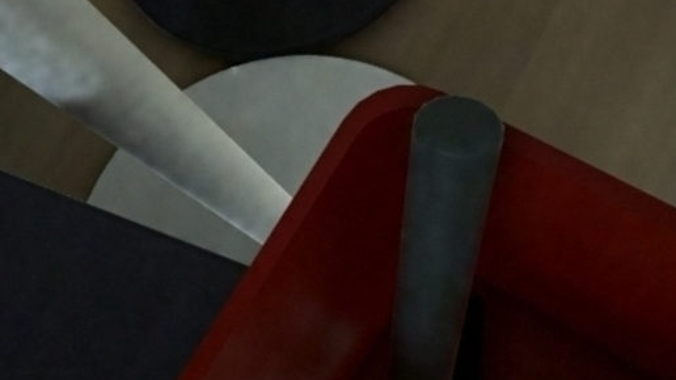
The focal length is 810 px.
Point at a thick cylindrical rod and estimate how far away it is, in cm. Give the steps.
Position in the image: (435, 282)
Edges: (397, 271), (472, 279)
Size in the image = √((472 - 397)² + (279 - 271)²) = 75 px
Real size ≈ 1.5 cm
Depth = focal length · real size / size in the image = 810 · 1.5 / 75 = 16.2 cm
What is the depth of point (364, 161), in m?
0.17
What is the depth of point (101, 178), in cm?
71.2
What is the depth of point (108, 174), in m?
0.71
